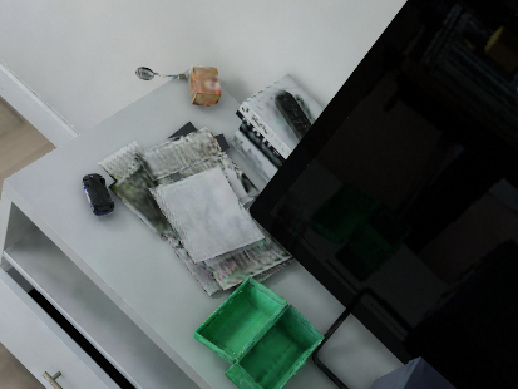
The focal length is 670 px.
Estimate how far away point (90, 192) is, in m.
1.037
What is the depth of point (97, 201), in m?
1.035
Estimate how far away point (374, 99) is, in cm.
86.0
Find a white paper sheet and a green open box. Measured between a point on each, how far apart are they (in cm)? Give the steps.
White paper sheet: at (207, 226), depth ≈ 110.2 cm
Green open box: at (242, 320), depth ≈ 106.2 cm
Gap in the image plane ≈ 16.2 cm
Depth gap = 110.2 - 106.2 = 4.0 cm
Total distance = √(gap in the image plane² + depth gap²) = √(16.2² + 4.0²) = 16.7 cm
